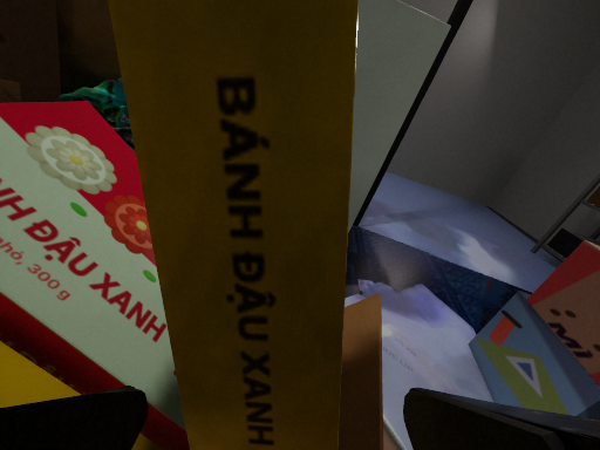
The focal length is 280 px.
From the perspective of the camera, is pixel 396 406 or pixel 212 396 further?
pixel 396 406

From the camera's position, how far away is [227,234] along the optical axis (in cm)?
7.1

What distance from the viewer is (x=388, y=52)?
2.315 feet

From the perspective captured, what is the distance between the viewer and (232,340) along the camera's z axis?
0.08 metres

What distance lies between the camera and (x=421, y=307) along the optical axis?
44.63 inches

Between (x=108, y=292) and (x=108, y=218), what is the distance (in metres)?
0.05

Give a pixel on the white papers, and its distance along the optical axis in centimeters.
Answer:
(429,306), 116.1 centimeters

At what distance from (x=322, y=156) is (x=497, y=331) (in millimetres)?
1133

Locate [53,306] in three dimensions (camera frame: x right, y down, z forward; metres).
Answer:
(-0.105, 0.035, 0.119)

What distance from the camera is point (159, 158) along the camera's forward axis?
66 mm

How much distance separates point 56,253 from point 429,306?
1.26m

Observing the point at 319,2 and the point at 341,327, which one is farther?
the point at 341,327

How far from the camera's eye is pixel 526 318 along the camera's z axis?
2.742 feet

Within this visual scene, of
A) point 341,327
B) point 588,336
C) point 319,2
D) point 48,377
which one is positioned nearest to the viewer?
point 319,2

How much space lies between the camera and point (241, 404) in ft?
0.29

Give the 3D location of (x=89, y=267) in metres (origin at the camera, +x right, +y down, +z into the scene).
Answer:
(-0.106, 0.022, 0.141)

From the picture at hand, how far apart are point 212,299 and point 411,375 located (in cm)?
91.6

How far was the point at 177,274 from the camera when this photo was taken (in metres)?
0.08
